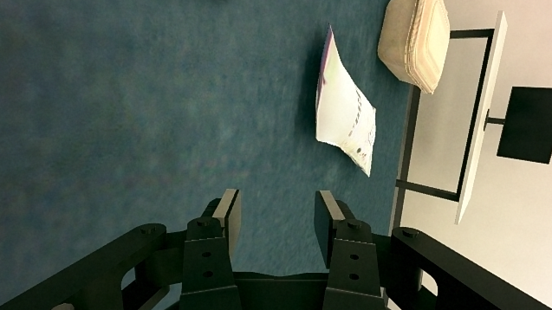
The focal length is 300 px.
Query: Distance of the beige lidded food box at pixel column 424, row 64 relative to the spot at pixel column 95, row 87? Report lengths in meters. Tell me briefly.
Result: 0.428 metres or so.
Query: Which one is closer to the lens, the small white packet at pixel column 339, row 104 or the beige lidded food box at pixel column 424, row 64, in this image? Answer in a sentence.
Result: The small white packet is closer.
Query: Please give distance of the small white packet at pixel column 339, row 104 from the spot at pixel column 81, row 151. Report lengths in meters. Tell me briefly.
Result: Somewhere around 0.243 metres.
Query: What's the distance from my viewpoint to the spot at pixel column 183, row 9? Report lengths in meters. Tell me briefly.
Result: 0.195 metres or so.
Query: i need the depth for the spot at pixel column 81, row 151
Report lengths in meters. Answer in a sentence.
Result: It's about 0.165 metres away.
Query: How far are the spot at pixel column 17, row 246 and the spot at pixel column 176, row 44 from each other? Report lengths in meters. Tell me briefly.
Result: Straight line: 0.142 metres.
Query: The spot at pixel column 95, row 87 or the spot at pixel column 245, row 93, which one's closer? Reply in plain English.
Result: The spot at pixel column 95, row 87, by the look of it.
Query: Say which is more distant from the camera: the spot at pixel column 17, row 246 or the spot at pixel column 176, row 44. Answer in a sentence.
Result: The spot at pixel column 176, row 44 is further away.
